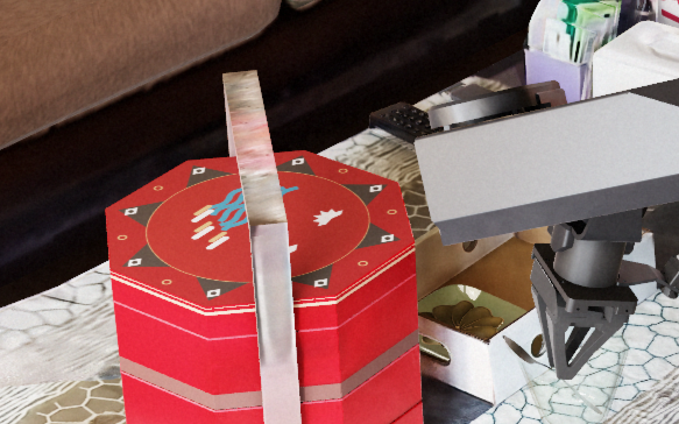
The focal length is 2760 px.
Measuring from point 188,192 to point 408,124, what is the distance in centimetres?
55.7

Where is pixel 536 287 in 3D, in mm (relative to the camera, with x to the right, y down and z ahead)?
(171, 65, 2404)

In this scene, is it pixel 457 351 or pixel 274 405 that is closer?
pixel 274 405

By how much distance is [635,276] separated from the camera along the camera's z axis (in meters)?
2.390

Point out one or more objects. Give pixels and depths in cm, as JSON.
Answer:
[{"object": "red tiered gift box", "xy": [232, 259], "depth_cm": 231.7}]

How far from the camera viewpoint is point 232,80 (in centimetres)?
243.1

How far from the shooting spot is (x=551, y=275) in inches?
93.52

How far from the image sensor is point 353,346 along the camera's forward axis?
2.298 m

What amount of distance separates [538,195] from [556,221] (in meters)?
0.030

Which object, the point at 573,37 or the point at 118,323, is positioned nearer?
the point at 118,323

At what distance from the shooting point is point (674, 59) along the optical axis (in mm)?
2870

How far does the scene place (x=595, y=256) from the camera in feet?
7.709

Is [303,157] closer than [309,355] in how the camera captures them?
No

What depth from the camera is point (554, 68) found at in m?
2.970

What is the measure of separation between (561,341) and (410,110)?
0.626m

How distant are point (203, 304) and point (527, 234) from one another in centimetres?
56.3

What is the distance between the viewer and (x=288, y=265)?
222.6 centimetres

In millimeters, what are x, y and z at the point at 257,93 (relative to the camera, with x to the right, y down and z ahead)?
(-71, -103, 2407)
